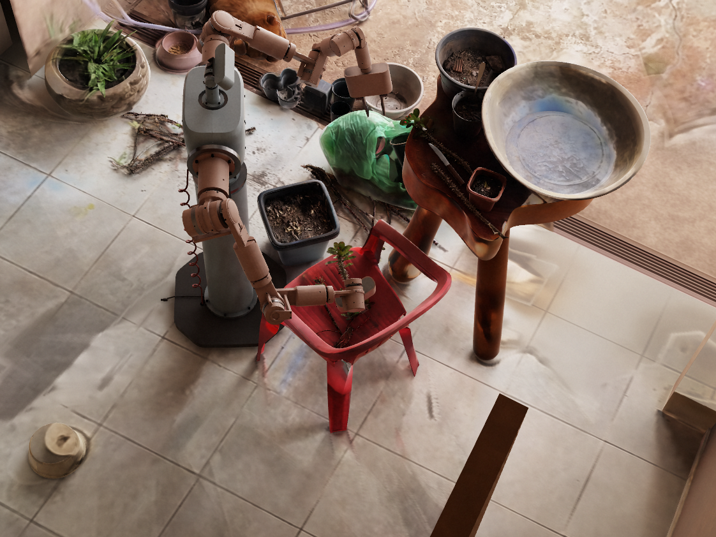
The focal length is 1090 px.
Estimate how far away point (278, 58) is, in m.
3.70
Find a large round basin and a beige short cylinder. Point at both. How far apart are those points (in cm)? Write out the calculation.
Large round basin: at (578, 106), depth: about 399.2 cm
Beige short cylinder: at (57, 448), depth: about 393.3 cm
Gap in the image plane: about 227.2 cm
Depth gap = 399.2 - 393.3 = 5.9 cm
Total distance = sqrt(gap in the image plane^2 + depth gap^2) = sqrt(227.2^2 + 5.9^2) = 227.3 cm
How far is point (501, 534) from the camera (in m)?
4.00
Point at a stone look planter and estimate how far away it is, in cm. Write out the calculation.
Pixel: (90, 82)
Opposite edges: (47, 91), (146, 57)
Span in pixels = sqrt((146 - 47)^2 + (91 - 57)^2) = 105 px
Real span: about 44.6 cm
Distance from the camera = focal length * real span / span in pixels = 1090 * 44.6 / 105 = 463.0 cm
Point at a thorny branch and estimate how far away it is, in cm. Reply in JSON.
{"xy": [341, 254], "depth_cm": 391.8}
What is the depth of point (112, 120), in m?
4.82
